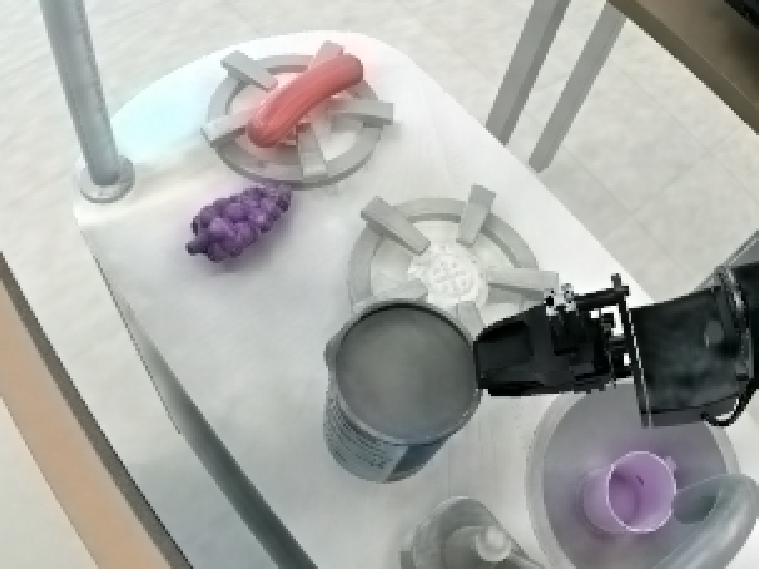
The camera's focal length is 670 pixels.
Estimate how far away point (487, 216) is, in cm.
44.6
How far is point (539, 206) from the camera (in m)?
0.47
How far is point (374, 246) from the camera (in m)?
0.42
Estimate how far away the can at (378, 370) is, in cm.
27.2
